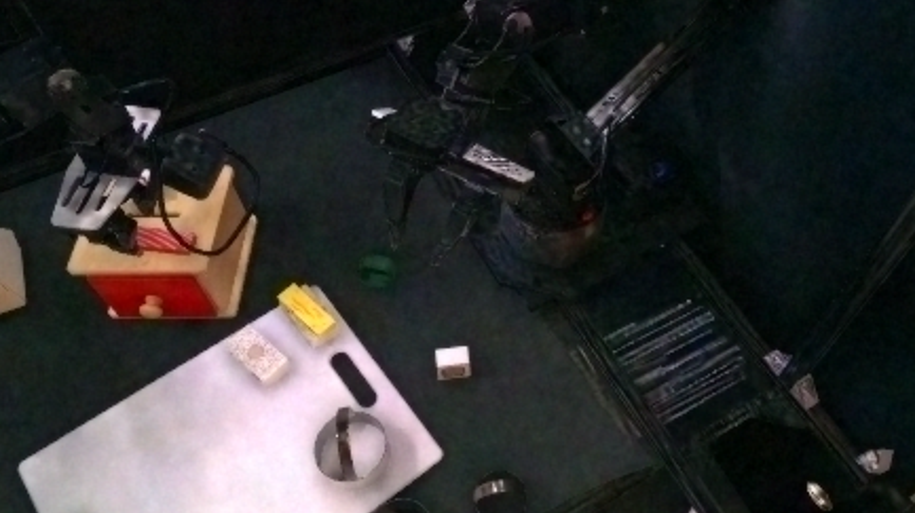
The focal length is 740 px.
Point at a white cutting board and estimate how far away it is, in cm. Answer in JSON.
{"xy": [187, 465], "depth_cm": 78.9}
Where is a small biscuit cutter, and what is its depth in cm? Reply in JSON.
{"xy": [499, 484], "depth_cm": 72.2}
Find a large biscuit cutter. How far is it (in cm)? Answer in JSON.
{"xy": [349, 471], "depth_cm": 73.8}
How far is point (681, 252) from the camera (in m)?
0.949
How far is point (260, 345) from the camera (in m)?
0.847
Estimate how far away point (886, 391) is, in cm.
77.8
